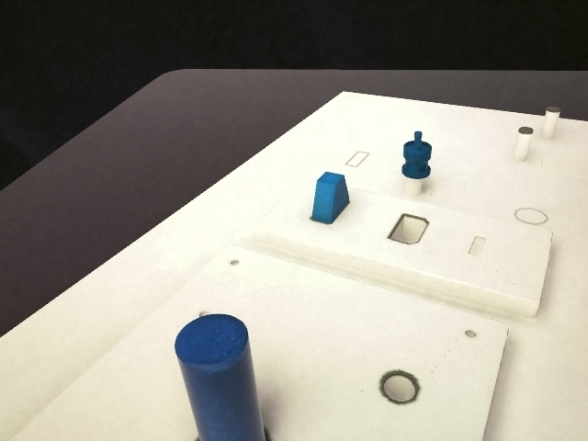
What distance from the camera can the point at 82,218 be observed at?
0.259 m

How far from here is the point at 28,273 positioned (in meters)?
0.221

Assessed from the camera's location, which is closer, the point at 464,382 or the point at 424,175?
the point at 464,382

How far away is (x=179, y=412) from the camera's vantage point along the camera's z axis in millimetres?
136

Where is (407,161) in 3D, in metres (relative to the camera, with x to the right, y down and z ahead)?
(0.055, -0.029, 0.237)

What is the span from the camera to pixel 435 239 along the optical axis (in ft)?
0.654

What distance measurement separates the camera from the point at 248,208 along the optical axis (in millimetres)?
246

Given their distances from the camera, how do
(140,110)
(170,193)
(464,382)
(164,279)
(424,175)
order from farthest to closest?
(140,110) > (170,193) > (424,175) > (164,279) > (464,382)

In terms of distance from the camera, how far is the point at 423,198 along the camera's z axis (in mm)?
244

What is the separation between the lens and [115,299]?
0.629 feet

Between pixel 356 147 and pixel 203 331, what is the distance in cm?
21.4

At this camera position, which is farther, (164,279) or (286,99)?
(286,99)

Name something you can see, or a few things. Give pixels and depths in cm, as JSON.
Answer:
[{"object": "blue cylinder", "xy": [226, 376], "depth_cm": 10.0}, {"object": "blue small block", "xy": [328, 199], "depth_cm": 21.1}]

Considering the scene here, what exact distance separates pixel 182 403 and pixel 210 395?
0.042 metres

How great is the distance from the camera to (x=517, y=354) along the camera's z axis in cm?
15.8

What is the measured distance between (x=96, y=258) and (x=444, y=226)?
0.156m

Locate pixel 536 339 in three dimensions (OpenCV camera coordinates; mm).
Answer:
(81, 40, 162)

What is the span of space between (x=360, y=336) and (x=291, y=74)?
35.4 cm
